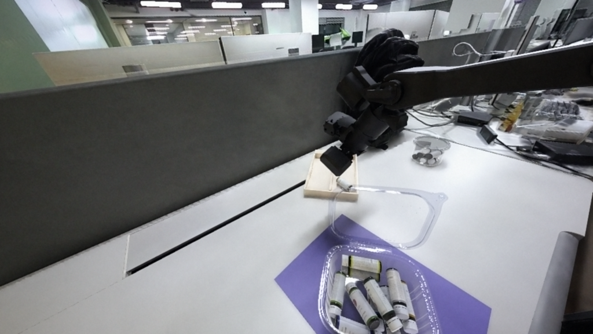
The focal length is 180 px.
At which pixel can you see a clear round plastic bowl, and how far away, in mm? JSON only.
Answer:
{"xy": [420, 154], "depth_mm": 706}

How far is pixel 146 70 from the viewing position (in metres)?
0.691

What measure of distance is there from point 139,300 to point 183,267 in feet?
0.299

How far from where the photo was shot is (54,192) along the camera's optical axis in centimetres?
43.4

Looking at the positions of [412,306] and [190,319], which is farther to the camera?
[190,319]

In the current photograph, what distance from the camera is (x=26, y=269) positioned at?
0.461 metres

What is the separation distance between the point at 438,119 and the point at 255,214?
118.5 cm

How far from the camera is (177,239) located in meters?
0.518

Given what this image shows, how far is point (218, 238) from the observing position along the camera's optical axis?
510mm

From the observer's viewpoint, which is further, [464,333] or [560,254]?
[560,254]

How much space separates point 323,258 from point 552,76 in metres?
0.441

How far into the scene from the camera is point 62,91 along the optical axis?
0.379 meters

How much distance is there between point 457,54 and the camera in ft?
4.480

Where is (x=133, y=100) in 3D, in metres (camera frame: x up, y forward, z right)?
(0.165, 0.447, -0.403)

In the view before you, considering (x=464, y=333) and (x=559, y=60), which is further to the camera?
(x=464, y=333)

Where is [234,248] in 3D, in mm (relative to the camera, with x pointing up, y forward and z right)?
(-216, 480, -165)

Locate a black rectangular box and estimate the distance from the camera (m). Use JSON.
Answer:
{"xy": [558, 155], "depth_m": 0.642}

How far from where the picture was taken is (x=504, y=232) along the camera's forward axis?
0.455 meters

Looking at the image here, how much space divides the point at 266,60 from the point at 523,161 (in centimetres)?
102.1
